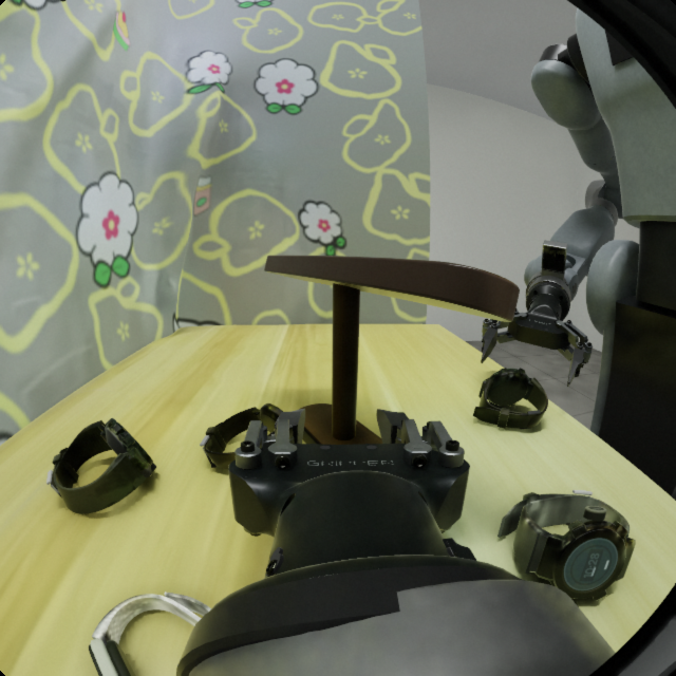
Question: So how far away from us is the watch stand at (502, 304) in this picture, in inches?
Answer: 4.6 inches

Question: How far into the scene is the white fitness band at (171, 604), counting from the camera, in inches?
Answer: 3.9 inches

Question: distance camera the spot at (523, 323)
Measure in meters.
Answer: 0.374 meters

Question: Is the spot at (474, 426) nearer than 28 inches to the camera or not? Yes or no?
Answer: yes

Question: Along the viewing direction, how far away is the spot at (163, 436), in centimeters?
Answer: 25.9 centimeters

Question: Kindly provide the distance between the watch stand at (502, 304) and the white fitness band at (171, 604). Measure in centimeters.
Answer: 19.5 centimeters

